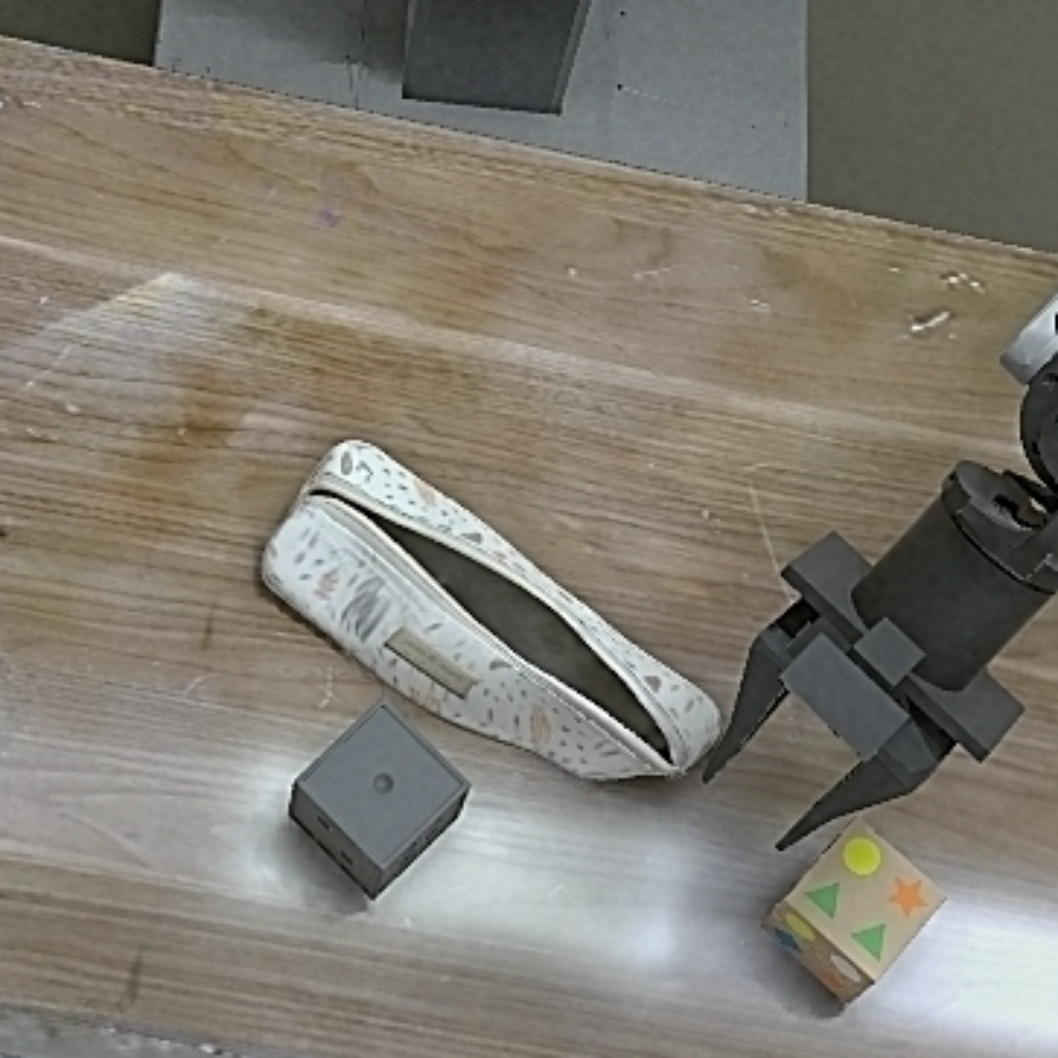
How much length does the pen bag at 450,654 have? Tell me briefly.
Roughly 20.0 centimetres.
is the pen bag at 450,654 over 4.6 centimetres wide
Yes or no?
Yes.
Compute the depth of the pen bag at 450,654 in camera coordinates. Tell me briefly.
The camera is 118.5 centimetres from the pen bag at 450,654.
